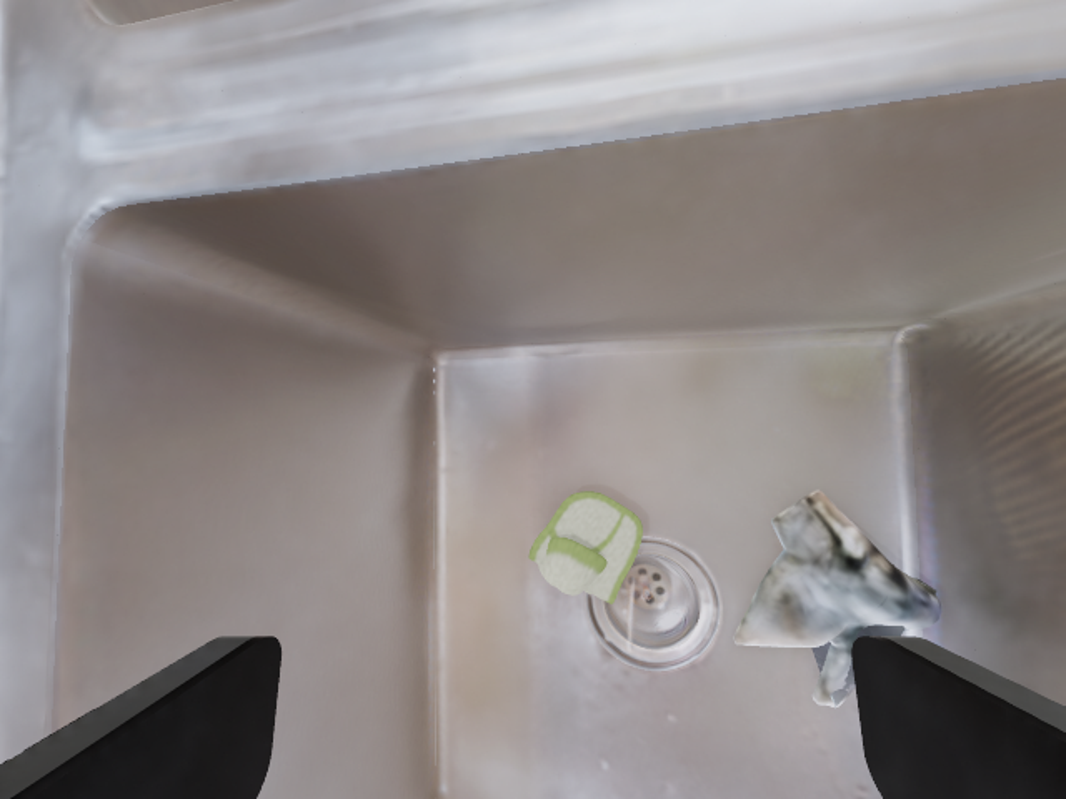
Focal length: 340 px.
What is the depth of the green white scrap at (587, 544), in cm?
28.2
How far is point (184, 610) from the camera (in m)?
0.12
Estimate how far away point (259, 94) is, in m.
0.09
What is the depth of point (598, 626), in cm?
31.6
